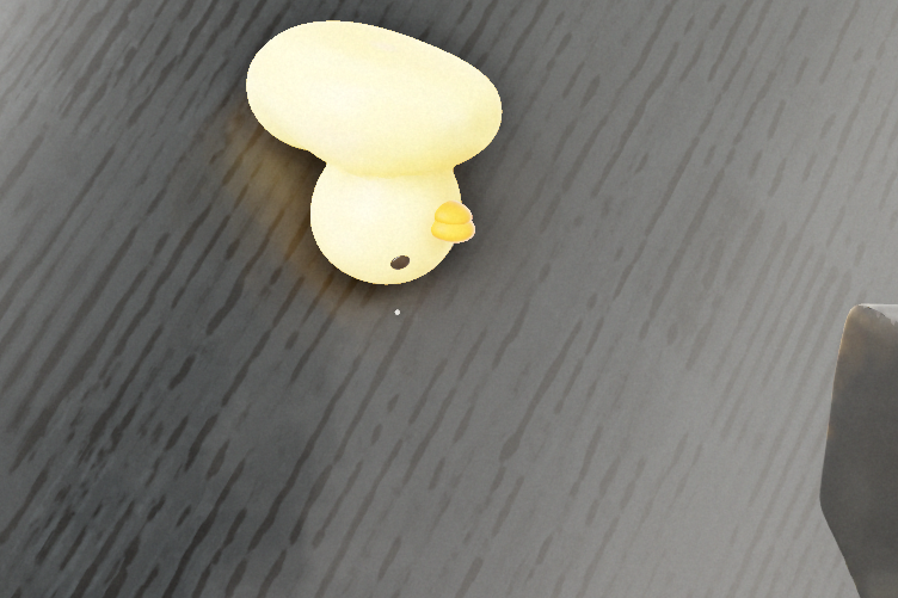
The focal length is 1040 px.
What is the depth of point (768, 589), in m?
0.219
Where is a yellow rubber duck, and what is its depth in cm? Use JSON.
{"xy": [413, 108], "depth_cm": 17.4}
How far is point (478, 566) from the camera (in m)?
0.208
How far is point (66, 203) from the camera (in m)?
0.202
